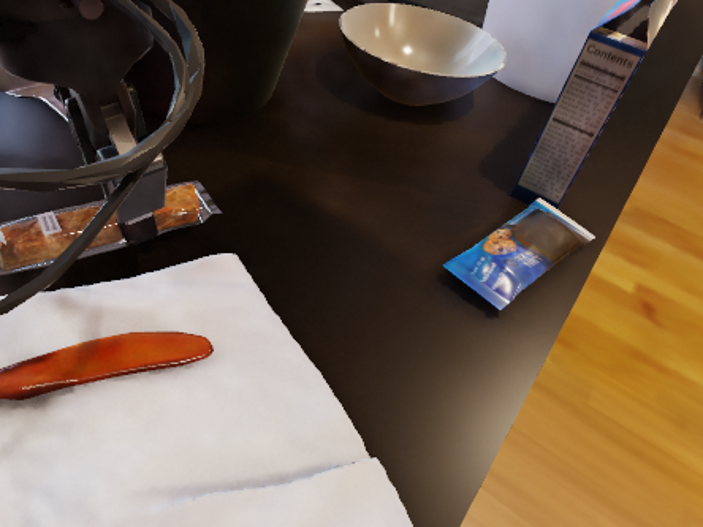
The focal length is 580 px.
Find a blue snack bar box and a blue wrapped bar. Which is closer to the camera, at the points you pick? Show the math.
Blue snack bar box: at (629, 22), depth: about 44.6 cm
Blue wrapped bar: at (512, 268), depth: about 38.6 cm
Depths: 38.6 < 44.6
Closer: blue wrapped bar
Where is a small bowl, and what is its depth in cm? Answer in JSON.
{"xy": [410, 57], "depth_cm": 63.3}
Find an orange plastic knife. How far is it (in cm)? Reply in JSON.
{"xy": [140, 355], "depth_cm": 28.9}
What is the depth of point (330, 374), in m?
0.324
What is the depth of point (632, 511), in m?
1.081
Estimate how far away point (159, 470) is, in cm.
25.1
